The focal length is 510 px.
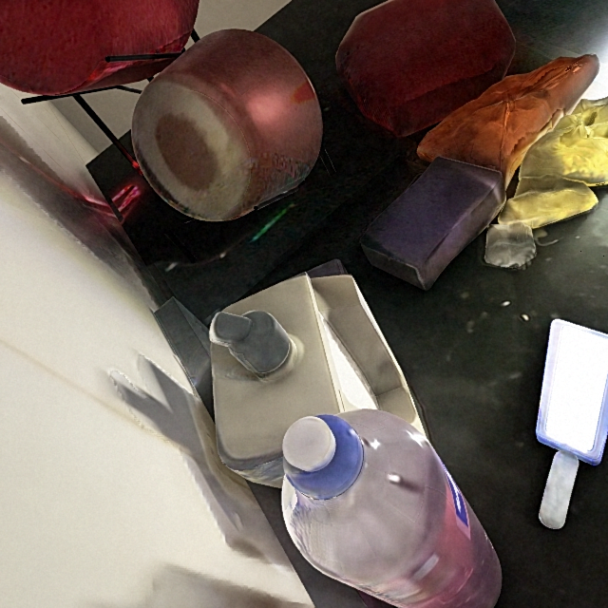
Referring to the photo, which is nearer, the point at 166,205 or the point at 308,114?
the point at 308,114

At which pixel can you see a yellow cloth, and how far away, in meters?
[574, 152], 0.412 meters

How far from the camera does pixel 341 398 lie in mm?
275

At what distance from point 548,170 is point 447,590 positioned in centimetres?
34.7

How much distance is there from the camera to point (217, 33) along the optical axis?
17.26 inches

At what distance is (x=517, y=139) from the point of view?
45.1 cm

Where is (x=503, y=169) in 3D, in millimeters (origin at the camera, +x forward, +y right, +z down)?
(444, 173, -116)

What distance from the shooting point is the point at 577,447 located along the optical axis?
0.311 m

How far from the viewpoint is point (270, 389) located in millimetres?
288

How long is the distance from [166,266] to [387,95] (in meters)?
0.309

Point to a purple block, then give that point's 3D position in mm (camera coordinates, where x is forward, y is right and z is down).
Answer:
(418, 241), at (428, 95, -52)

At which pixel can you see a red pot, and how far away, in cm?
[224,88], 37.8 cm

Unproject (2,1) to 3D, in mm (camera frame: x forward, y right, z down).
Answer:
(325, -191, -191)

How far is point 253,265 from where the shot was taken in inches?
21.16

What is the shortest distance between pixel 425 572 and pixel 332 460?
0.200 feet

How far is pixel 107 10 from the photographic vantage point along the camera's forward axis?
328mm

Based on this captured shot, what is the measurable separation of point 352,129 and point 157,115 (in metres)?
0.268

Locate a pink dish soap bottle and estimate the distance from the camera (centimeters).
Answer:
(338, 510), 15.9 centimeters

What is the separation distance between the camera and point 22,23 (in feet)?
1.091

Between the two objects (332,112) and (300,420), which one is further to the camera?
(332,112)

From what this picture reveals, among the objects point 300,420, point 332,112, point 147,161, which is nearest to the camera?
point 300,420
